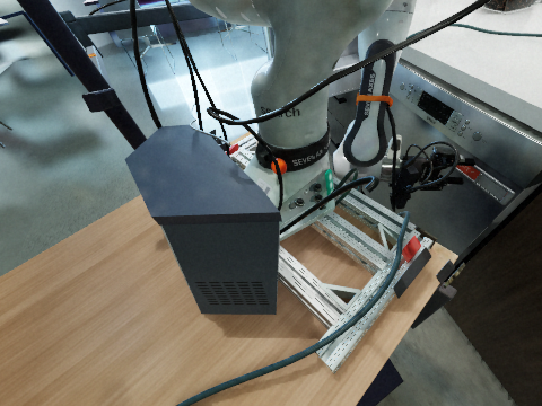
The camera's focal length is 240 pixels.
<question>How far away from the viewer does the thick cable at (360, 315) sit?
(1) 192 mm
(2) 322 mm
(3) 538 mm</question>
<answer>(2)</answer>
<question>is the spot at pixel (361, 164) closer than 420 mm to the camera
(1) No
(2) Yes</question>
<answer>(1)</answer>
<question>Let me know the depth of the spot at pixel (197, 133).
(1) 1661 mm
(2) 347 mm
(3) 759 mm
(4) 3635 mm</question>
<answer>(2)</answer>
<question>I'd like the distance from the camera to the spot at pixel (262, 328).
(1) 1095 mm
(2) 551 mm
(3) 777 mm
(4) 391 mm</question>
<answer>(4)</answer>
